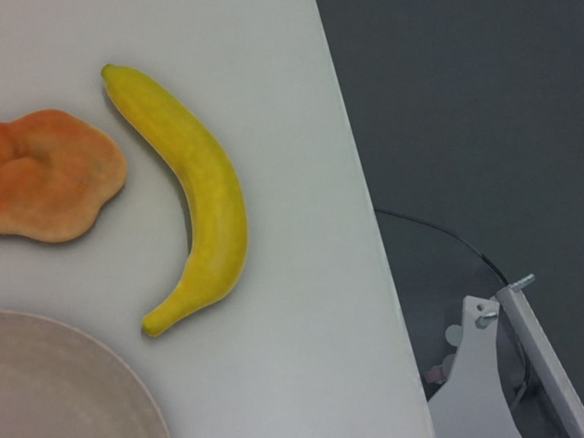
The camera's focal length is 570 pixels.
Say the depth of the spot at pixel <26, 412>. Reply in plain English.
It's 31.8cm away.

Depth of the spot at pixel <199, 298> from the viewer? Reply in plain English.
34.0cm or so.

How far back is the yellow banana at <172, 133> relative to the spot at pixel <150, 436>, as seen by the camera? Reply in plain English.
Roughly 5.5cm farther from the camera.

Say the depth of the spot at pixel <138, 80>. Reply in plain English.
38.4cm.

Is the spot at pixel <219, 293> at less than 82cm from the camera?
Yes.

